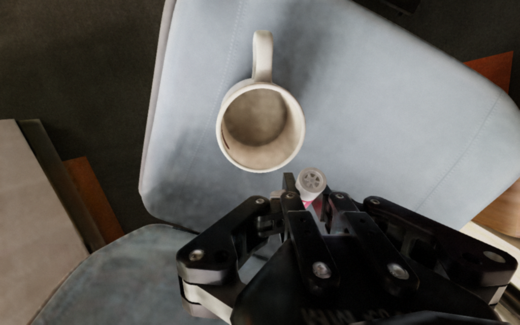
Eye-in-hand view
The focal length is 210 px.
How far must the end effector move forward until its tips are level with the white mug seen at (276,126)? Tell me briefly.
5.8 inches from the fingertips.
In the left-right direction, how far is the white mug seen at (276,126) from the fingers? Tell me briefly.
0.3 inches to the left or so.
